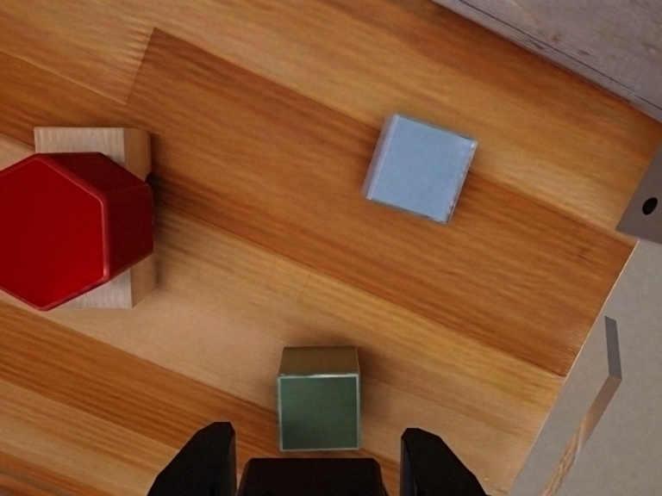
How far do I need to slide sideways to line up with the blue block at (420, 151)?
3.3 centimetres to the right

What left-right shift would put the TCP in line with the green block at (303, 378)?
0.6 centimetres to the left

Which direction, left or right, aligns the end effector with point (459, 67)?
right

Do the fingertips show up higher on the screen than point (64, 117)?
no

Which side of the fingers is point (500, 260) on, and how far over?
7.0 centimetres to the right

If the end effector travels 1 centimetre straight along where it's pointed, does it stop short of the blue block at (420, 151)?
yes

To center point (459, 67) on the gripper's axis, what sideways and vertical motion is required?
5.1 centimetres to the right, 12.7 centimetres up

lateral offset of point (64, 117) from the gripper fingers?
9.6 centimetres to the left

